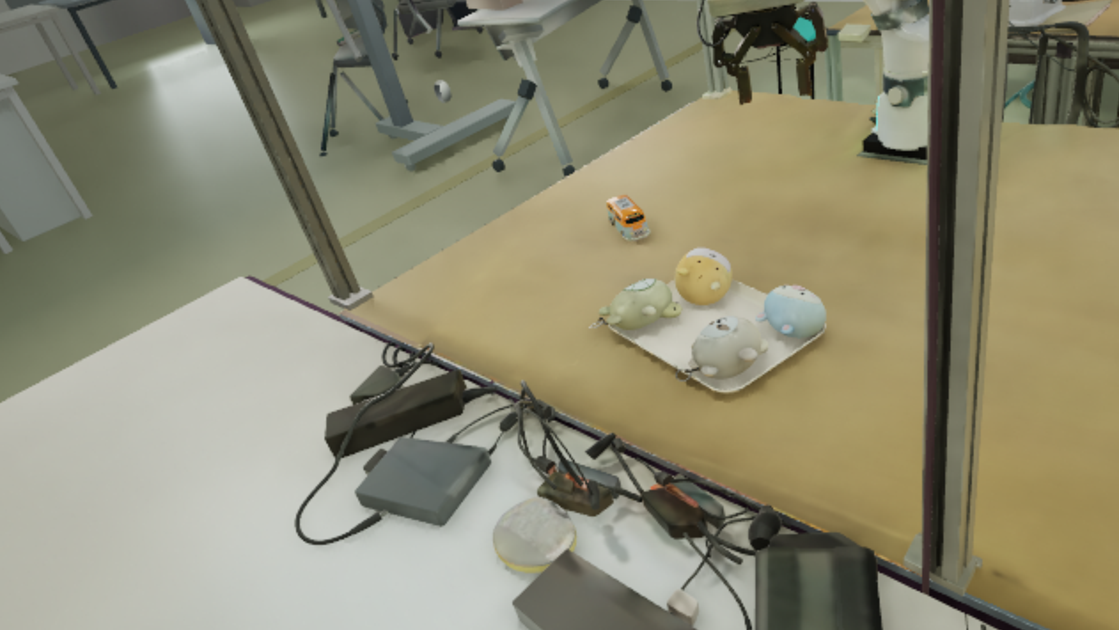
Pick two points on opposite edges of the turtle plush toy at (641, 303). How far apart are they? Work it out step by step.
True size ≈ 11.6 cm
Edge pixels: (602, 315), (671, 294)
Apparent size = √((671 − 602)² + (315 − 294)²) = 72 px
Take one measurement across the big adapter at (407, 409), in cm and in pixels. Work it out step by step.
True size ≈ 17.4 cm
Edge pixels: (353, 430), (466, 388)
Apparent size = √((466 − 353)² + (430 − 388)²) = 121 px
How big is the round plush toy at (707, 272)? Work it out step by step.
True size ≈ 9.2 cm
Edge pixels: (683, 297), (723, 257)
Apparent size = √((723 − 683)² + (297 − 257)²) = 57 px
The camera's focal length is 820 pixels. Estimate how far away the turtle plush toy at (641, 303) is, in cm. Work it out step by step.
Depth = focal length × true size / apparent size = 820 × 11.6 / 72 = 132.1 cm
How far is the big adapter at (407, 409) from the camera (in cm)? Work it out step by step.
Depth = focal length × true size / apparent size = 820 × 17.4 / 121 = 117.9 cm
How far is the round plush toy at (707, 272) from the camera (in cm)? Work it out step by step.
Depth = focal length × true size / apparent size = 820 × 9.2 / 57 = 132.4 cm
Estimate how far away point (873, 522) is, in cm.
93.6
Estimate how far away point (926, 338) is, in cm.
69.3
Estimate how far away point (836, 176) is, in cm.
167.8
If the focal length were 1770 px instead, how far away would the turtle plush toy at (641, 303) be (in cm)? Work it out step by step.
Depth = focal length × true size / apparent size = 1770 × 11.6 / 72 = 285.2 cm
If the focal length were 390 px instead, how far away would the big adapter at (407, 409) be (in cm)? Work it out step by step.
Depth = focal length × true size / apparent size = 390 × 17.4 / 121 = 56.1 cm
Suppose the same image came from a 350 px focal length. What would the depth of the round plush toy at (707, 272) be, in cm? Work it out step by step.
Depth = focal length × true size / apparent size = 350 × 9.2 / 57 = 56.5 cm
